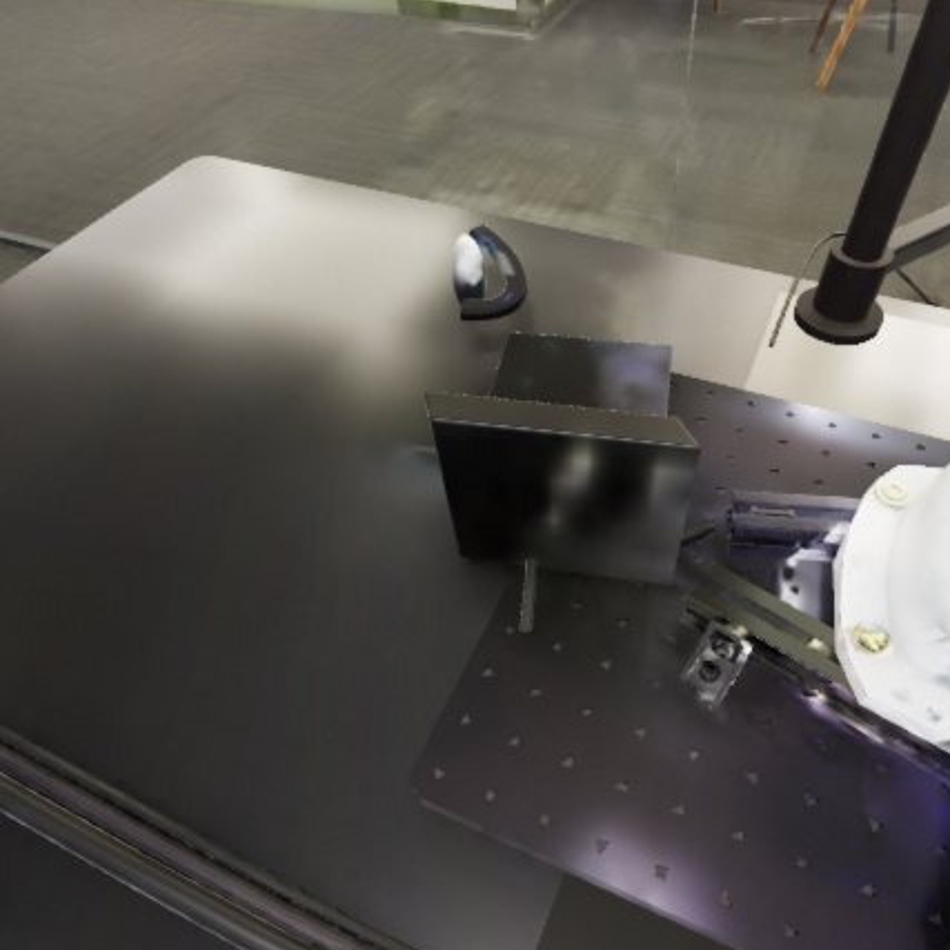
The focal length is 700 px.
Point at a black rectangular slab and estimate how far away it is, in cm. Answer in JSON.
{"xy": [615, 490], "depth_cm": 31.0}
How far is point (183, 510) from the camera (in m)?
0.42
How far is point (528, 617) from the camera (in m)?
0.34
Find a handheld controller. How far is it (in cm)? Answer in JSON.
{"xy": [463, 259], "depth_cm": 50.5}
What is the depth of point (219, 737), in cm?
33.4
